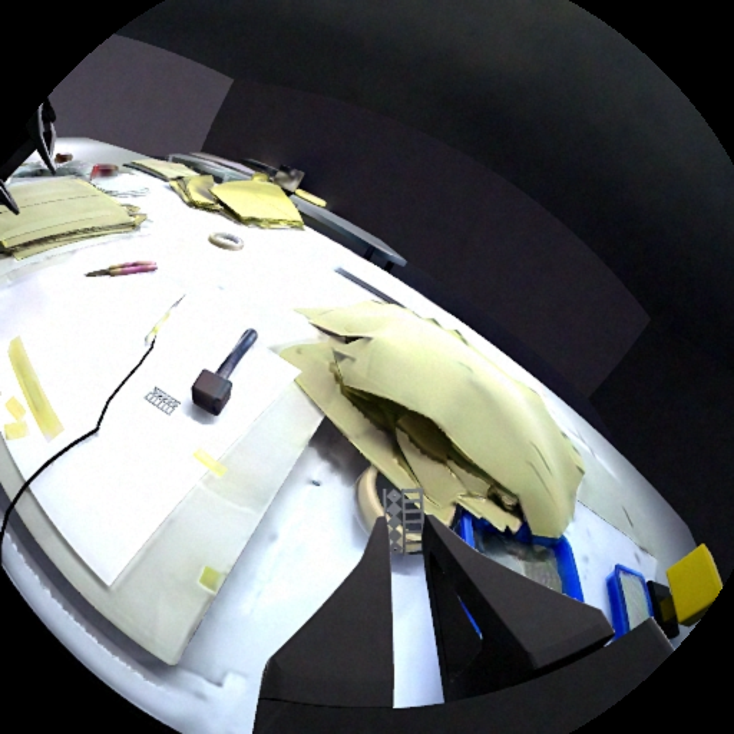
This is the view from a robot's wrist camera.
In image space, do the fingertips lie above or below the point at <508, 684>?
Above.
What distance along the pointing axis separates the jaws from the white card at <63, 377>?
5.2 cm.
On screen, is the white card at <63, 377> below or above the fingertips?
Above.
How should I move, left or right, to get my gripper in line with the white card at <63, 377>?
Left.
